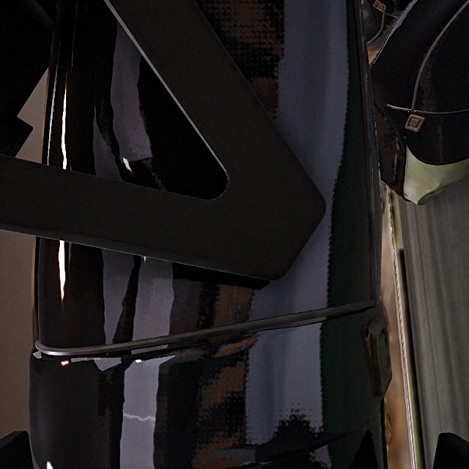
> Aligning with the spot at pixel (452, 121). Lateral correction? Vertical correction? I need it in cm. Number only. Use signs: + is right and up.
(+16.7, +6.1)
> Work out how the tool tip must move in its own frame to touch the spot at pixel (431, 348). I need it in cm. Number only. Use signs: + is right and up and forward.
(+20.9, -17.5, +32.6)
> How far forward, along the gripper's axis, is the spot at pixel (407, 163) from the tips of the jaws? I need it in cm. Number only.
31.1
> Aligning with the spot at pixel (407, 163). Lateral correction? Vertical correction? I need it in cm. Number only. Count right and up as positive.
(+15.4, +2.2)
